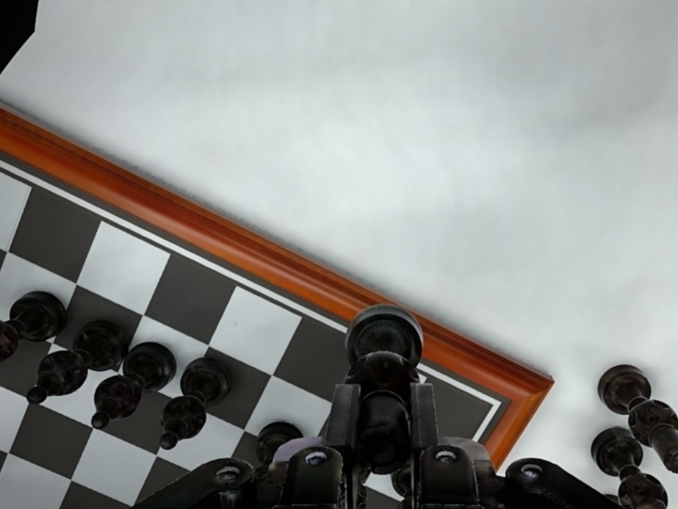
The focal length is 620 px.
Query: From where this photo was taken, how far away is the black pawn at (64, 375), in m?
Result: I'd estimate 0.306 m.
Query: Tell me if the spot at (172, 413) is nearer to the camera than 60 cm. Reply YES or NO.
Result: YES
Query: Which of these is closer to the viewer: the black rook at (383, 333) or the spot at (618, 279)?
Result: The black rook at (383, 333) sits closer.
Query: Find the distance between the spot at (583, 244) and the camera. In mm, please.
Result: Maybe 337 mm.
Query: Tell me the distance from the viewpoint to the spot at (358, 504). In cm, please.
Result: About 31.0 cm from the camera.
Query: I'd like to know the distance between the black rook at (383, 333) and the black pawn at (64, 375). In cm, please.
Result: It comes to 16.9 cm.
